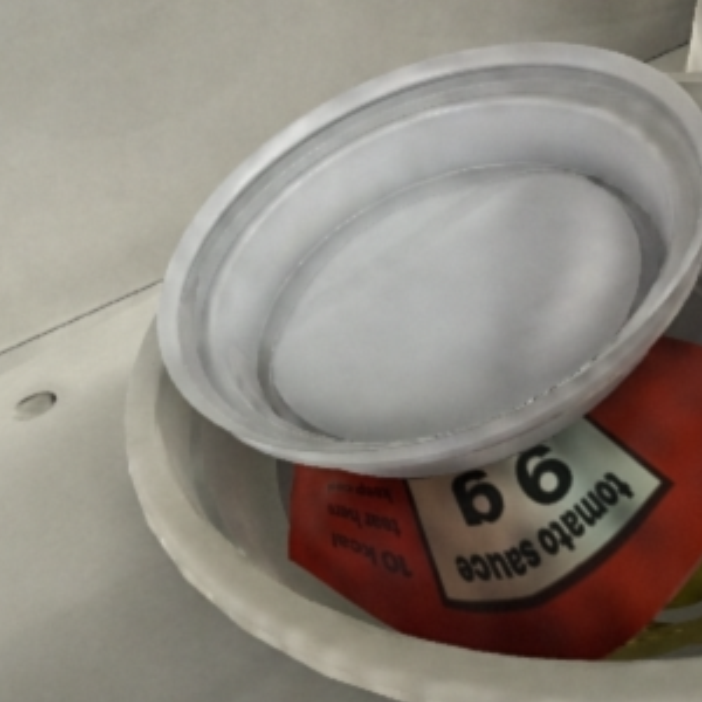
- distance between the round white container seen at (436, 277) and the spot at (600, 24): 19.3 centimeters
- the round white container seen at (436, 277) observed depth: 18.1 centimeters
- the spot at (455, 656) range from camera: 11.5 centimeters
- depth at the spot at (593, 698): 10.8 centimeters
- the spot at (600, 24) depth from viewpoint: 33.7 centimeters
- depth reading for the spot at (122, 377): 27.1 centimeters
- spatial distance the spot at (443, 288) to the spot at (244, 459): 4.7 centimeters
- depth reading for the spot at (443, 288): 17.8 centimeters
